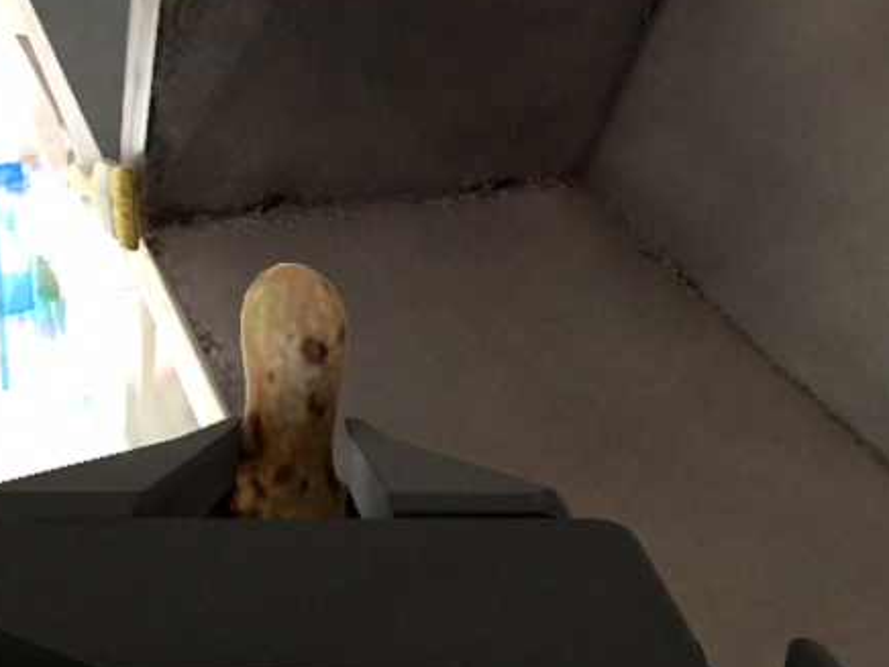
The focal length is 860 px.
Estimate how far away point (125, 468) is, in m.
0.105
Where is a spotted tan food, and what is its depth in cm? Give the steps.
Location: (278, 339)
Endpoints: (246, 390), (340, 392)
Apparent size = √((340 − 246)² + (392 − 390)²) = 94 px
Actual size ≈ 1.6 cm
Depth = focal length × actual size / apparent size = 860 × 1.6 / 94 = 14.6 cm
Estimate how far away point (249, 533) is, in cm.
8.4
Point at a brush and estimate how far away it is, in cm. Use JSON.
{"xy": [102, 186], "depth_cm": 58.3}
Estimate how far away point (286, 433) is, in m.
0.147
